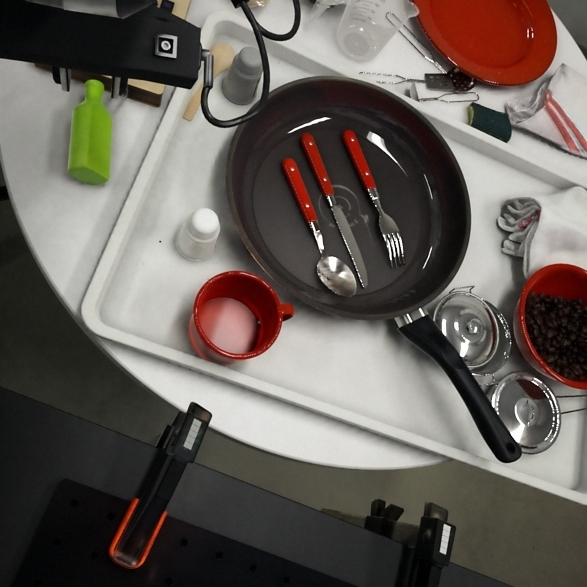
Determine whether the small green bottle is wider than 30 mm. True or false? Answer: true
Please tell me how long the small green bottle is. Report lengths in mm. Number only. Answer: 122
i need the depth for the small green bottle
Report lengths in mm. Number only. Answer: 655
